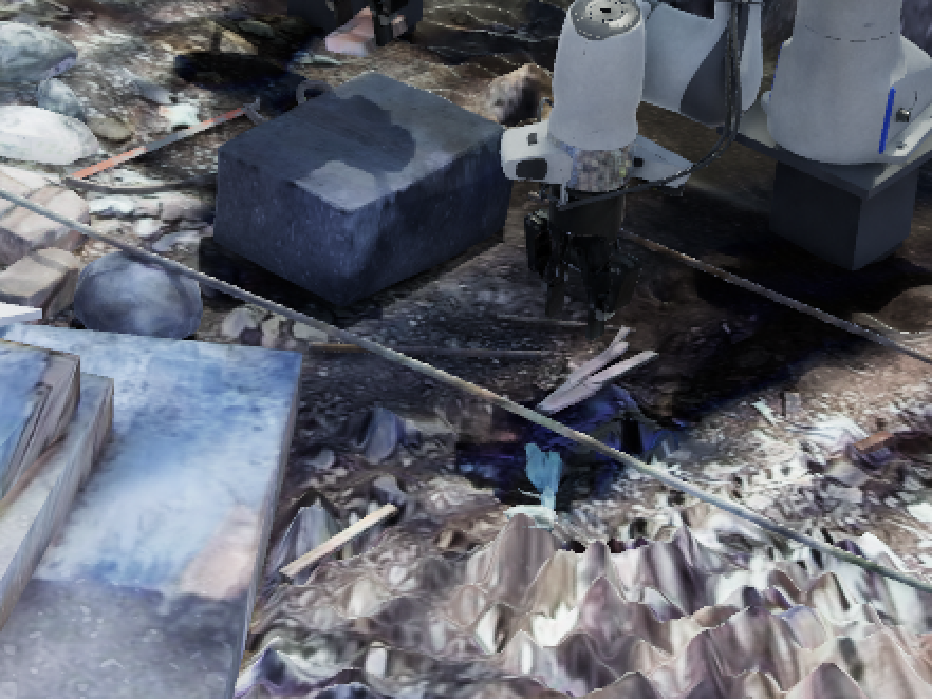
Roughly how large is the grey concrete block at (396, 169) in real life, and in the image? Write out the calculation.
Actual span ≈ 31.9 cm
Edge pixels: (234, 251), (494, 121)
Apparent span = sqrt((494 - 234)^2 + (251 - 121)^2) = 291 px
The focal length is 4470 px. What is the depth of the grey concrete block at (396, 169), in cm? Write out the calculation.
Depth = focal length * actual span / apparent span = 4470 * 31.9 / 291 = 490.0 cm
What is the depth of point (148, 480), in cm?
423.6
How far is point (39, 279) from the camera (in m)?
4.57
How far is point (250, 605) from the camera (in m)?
4.13
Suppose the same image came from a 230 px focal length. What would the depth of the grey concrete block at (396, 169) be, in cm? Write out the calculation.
Depth = focal length * actual span / apparent span = 230 * 31.9 / 291 = 25.2 cm
